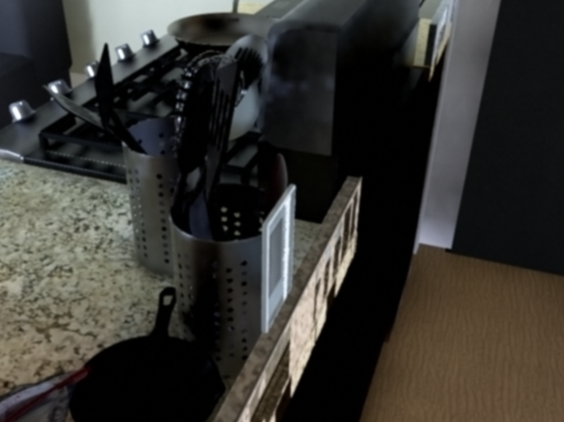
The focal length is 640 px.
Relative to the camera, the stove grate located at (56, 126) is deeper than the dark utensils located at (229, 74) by 0.580 meters.
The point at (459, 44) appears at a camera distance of 2.109 meters.
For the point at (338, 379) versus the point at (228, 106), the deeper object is the point at (338, 379).
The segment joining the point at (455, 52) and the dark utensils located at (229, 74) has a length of 1.731 meters.
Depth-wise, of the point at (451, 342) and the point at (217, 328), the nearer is the point at (217, 328).
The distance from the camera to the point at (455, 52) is 2.123 meters.
